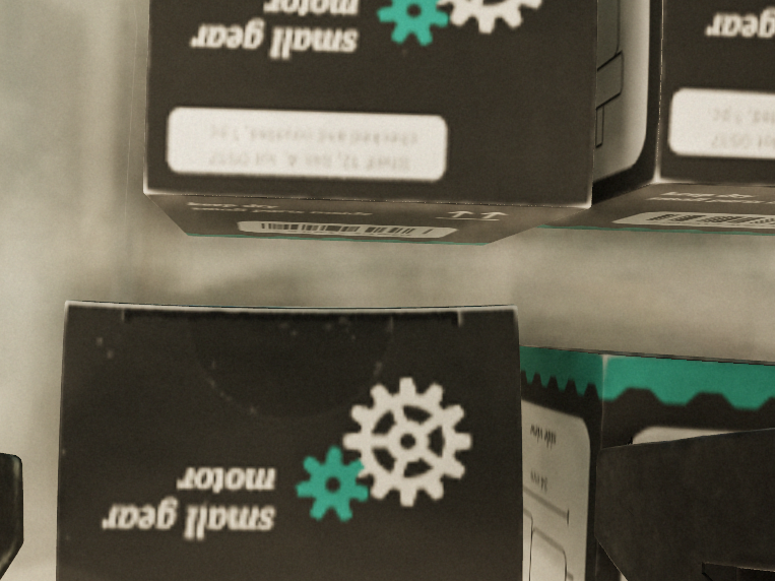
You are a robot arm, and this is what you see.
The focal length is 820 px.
Which gripper-frame move puts the fingers right at the spot at [300, 78]?
The fingertips need to go 0.001 meters left, 0.051 meters up and 0.014 meters forward.
How much approach distance remains between the fingertips and the spot at [452, 192]?
0.013 meters along the approach axis.
how much left or right till im lined up with the spot at [452, 192]
About 0.018 meters right, I think.
